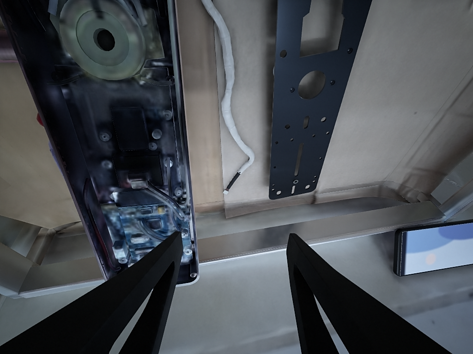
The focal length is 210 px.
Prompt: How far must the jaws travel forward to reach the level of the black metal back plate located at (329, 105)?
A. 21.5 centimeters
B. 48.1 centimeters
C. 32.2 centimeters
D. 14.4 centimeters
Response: D. 14.4 centimeters

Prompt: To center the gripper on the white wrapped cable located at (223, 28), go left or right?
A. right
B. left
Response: B. left

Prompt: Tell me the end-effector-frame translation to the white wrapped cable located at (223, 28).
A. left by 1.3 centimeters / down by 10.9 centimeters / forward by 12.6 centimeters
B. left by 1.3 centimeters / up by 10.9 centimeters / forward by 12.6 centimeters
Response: B. left by 1.3 centimeters / up by 10.9 centimeters / forward by 12.6 centimeters

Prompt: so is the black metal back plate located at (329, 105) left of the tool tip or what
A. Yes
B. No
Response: B. No

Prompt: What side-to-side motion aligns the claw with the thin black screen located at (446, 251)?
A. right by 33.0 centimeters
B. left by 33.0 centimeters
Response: A. right by 33.0 centimeters

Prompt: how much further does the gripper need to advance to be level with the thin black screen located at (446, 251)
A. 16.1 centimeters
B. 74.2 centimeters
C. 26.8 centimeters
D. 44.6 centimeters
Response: A. 16.1 centimeters

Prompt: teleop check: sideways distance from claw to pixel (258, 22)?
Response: Right by 1.6 centimeters

